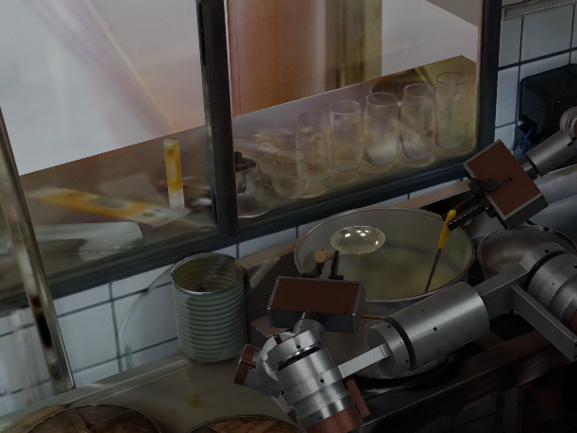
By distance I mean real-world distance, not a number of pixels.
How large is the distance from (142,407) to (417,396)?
57.1 centimetres

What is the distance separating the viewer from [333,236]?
2.491m

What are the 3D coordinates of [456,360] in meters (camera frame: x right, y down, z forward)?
(0.344, 0.295, 2.531)

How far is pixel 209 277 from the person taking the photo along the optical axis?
2719 millimetres

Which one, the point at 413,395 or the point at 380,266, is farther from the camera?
the point at 380,266

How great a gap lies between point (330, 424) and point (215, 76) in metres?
1.117

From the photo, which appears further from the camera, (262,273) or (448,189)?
(448,189)

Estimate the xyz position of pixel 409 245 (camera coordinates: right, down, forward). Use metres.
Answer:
(0.260, 0.062, 2.660)

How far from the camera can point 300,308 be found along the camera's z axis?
81.44 inches

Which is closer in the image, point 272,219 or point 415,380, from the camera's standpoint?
point 415,380

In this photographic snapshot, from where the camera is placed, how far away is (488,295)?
5.651 feet

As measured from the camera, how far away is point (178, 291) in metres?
2.593

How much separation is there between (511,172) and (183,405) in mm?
840

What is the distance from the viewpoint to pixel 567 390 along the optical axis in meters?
3.096

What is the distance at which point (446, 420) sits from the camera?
3.351m

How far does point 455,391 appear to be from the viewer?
8.078 feet

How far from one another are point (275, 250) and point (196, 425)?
17.35 inches
